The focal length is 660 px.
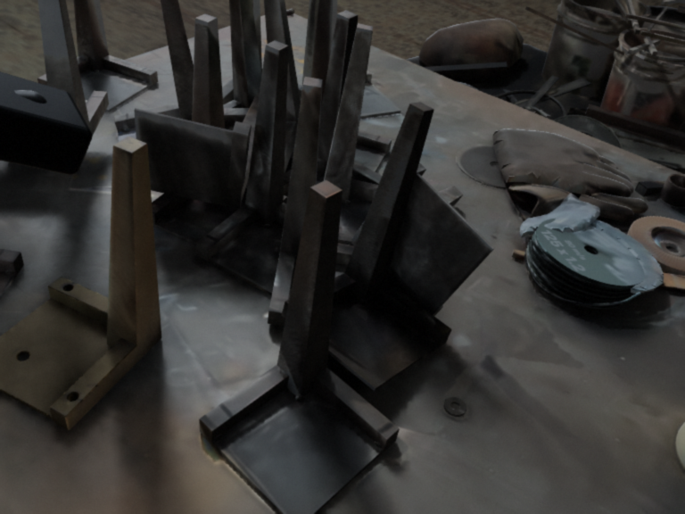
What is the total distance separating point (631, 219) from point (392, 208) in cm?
38.3

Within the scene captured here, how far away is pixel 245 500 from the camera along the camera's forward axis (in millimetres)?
482

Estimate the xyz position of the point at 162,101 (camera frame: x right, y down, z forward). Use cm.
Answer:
(-25.0, -21.7, 91.9)

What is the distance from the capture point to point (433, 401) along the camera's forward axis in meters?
0.573

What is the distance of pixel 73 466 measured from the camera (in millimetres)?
486

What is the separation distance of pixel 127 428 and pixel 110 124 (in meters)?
0.476

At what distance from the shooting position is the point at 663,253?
0.758m

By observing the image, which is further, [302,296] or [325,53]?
[325,53]

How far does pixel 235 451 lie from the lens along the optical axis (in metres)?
0.507

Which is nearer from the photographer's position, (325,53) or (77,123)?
(77,123)

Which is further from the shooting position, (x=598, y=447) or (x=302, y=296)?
(x=598, y=447)

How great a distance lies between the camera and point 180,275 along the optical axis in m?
0.655

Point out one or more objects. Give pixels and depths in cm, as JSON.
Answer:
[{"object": "yellow bracket", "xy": [89, 333], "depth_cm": 57.8}, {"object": "work glove", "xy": [533, 168], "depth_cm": 83.7}, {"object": "metal bracket", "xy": [372, 317], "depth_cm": 61.9}]

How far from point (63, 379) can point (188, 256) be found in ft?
0.610

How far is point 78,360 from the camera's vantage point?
55.4 cm

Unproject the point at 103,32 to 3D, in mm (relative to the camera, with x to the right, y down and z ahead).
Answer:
(-341, -319, 940)

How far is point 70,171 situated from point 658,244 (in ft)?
2.329

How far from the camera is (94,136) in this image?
0.828m
